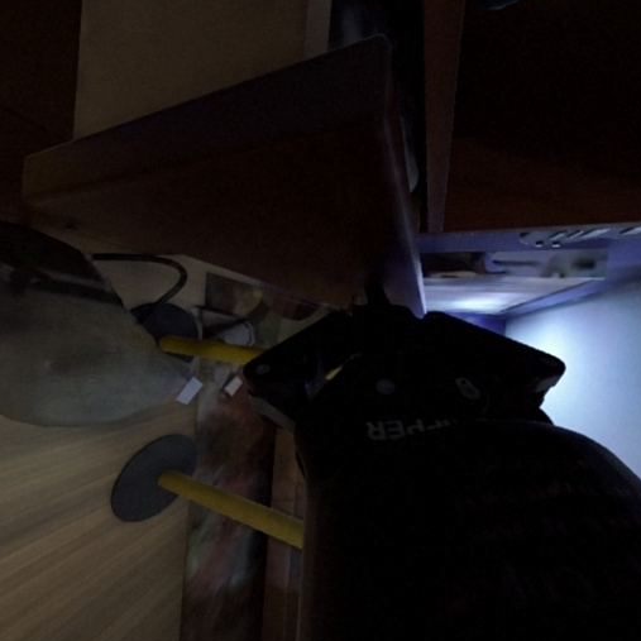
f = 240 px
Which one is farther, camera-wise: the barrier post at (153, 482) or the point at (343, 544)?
barrier post at (153, 482)
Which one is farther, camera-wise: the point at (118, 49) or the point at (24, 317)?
point at (24, 317)
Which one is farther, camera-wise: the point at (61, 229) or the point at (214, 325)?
point at (214, 325)
